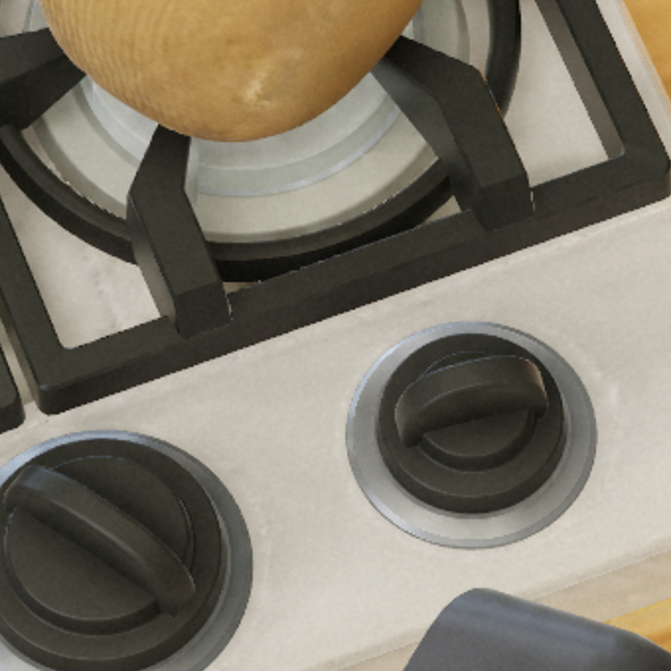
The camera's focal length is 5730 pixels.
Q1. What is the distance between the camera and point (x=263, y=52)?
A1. Its depth is about 113 centimeters.

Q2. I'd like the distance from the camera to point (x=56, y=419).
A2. About 116 centimeters.

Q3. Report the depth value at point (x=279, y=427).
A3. Looks like 116 centimeters.

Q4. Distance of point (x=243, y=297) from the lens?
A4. 116 centimeters.

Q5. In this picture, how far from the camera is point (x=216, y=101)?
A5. Close to 113 centimeters.

